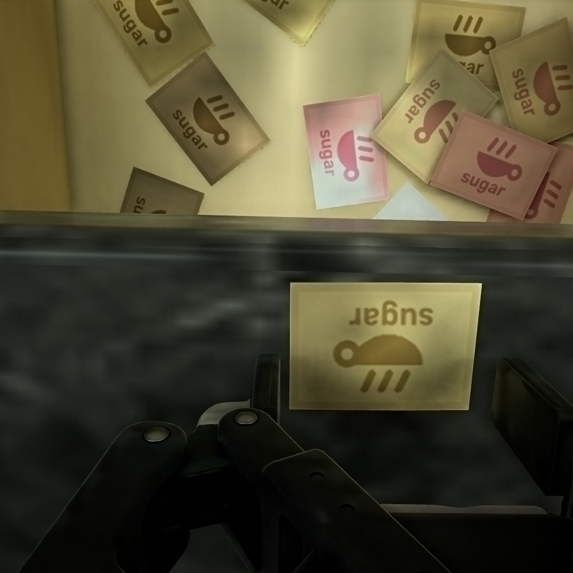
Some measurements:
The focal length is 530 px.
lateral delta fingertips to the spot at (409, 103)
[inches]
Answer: right: 1.4 in
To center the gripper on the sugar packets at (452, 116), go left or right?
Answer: right
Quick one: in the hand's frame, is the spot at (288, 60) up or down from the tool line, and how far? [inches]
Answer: up: 4.4 in
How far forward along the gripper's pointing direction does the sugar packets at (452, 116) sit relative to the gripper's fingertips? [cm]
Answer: 15.4 cm
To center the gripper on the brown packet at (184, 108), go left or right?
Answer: left
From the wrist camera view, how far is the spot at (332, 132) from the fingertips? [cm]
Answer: 17.4 cm
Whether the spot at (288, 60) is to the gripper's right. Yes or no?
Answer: no
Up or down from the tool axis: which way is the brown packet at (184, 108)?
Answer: up
